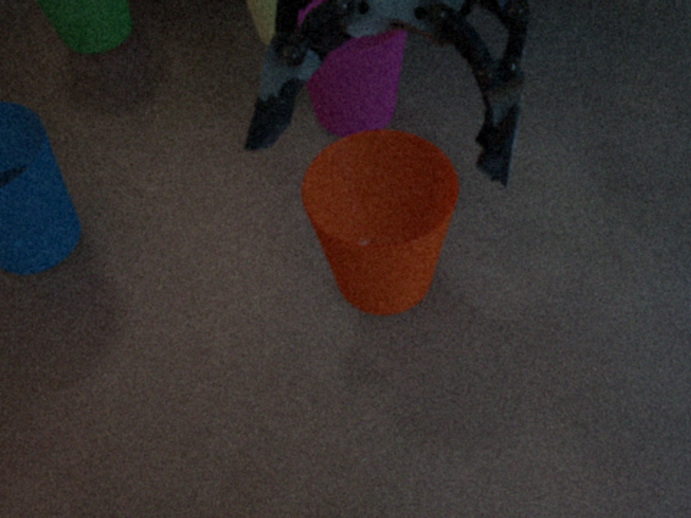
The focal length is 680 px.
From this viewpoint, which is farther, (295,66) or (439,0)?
(295,66)

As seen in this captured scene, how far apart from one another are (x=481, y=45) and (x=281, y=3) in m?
0.101

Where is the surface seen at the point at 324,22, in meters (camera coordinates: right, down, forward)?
(-0.009, -0.106, 0.307)

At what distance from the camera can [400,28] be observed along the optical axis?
330 millimetres

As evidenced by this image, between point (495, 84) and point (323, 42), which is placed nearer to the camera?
point (495, 84)

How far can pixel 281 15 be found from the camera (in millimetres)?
329

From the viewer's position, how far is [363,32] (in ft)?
1.080

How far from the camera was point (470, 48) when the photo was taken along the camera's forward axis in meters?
0.292

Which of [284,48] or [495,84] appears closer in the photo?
[495,84]

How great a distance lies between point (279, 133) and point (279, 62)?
0.036 metres

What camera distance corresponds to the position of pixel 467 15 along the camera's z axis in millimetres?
327

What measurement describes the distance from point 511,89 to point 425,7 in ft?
0.176

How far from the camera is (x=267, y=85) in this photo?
0.333 metres

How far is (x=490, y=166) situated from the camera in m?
0.294

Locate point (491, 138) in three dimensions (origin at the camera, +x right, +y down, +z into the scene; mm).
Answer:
(62, -51, 291)

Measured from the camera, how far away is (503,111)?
0.289 metres
